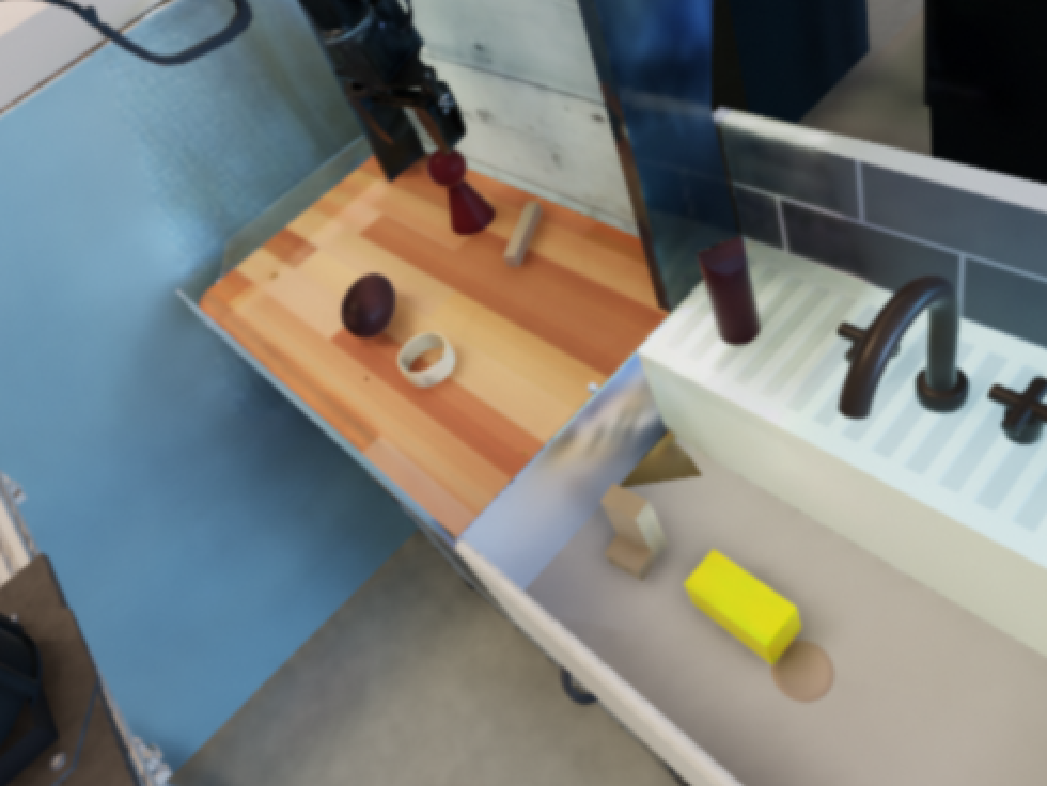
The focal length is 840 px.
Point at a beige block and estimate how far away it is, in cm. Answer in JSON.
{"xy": [637, 549], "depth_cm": 53.7}
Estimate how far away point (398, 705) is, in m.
1.01
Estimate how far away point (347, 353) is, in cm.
63.6
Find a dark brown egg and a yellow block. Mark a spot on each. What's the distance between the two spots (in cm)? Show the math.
Dark brown egg: at (370, 321), depth ≈ 61.1 cm
Yellow block: at (731, 588), depth ≈ 48.6 cm
Difference in the image plane ≈ 28.0 cm
Depth difference = 61.1 − 48.6 = 12.5 cm
Distance = √(difference in the image plane² + depth difference²) = √(28.0² + 12.5²) = 30.7 cm
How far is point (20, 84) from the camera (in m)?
0.75
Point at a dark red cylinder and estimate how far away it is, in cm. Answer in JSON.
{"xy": [740, 304], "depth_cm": 49.3}
